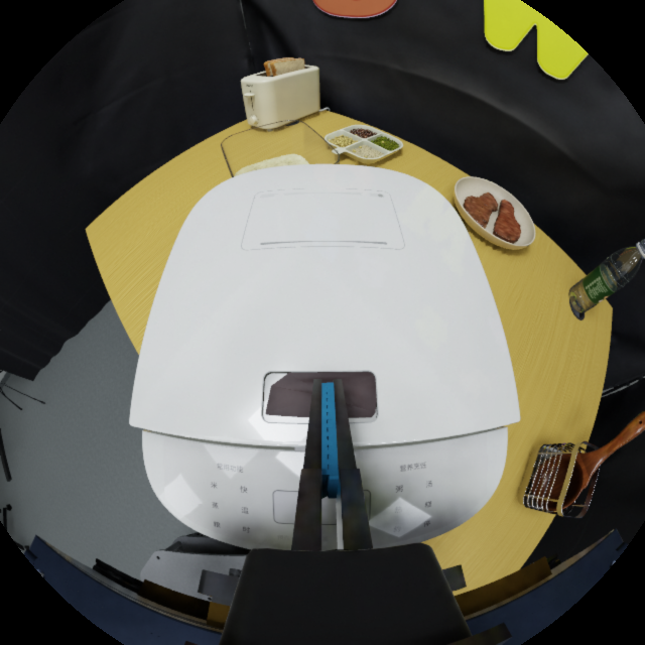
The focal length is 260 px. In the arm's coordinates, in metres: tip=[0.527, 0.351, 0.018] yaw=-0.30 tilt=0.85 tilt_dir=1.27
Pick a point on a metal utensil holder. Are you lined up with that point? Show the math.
Metal utensil holder: at (523, 500)
Spot straight below the gripper: (327, 396)
Error right in the image ≈ 0.286 m
Error up in the image ≈ -0.160 m
Image right, in the arm's axes = (cos(yaw), sin(yaw)) = (cos(-0.30), sin(-0.30)) = (0.955, -0.296)
Image up, in the arm's axes = (-sin(yaw), cos(yaw)) = (0.296, 0.955)
Move = error right × image right + error up × image up = 0.286 × (0.955, -0.296) + (-0.160) × (0.296, 0.955) = (0.226, -0.237) m
New position = tip + move = (0.527, 0.351) + (0.226, -0.237) = (0.753, 0.114) m
Length of the move = √(0.226² + (-0.237)²) = 0.327 m
Lined up (within 0.02 m)? 0.327 ≥ 0.02, so no
